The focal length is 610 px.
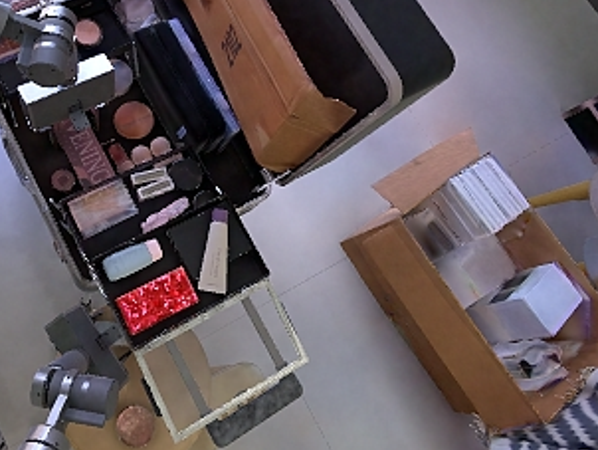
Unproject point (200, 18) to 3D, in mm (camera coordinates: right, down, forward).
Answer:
(-187, -396, 1129)

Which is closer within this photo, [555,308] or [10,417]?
[10,417]

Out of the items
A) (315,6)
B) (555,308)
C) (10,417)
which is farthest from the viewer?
(555,308)

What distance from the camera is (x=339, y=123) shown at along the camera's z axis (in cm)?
94.1

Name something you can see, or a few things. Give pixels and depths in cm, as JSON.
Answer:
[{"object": "packaging", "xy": [456, 211], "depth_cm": 168.9}, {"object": "open cardboard box", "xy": [482, 373], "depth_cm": 165.5}, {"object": "brown cardboard", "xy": [305, 119], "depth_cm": 94.4}]

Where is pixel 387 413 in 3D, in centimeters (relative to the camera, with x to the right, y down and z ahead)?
(21.7, 49.8, 183.4)

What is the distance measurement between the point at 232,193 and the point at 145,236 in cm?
26.2

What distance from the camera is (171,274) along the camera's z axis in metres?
1.005

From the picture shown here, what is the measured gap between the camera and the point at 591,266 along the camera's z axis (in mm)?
1735

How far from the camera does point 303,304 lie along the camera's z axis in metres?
1.814

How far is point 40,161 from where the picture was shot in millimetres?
1101

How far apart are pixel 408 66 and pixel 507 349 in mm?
1213

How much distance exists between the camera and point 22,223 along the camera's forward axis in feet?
5.118

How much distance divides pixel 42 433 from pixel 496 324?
4.353 ft

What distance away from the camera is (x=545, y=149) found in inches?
89.14

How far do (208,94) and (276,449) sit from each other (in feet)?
3.279

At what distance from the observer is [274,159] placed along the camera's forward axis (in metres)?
1.083

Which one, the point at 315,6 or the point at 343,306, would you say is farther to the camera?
the point at 343,306
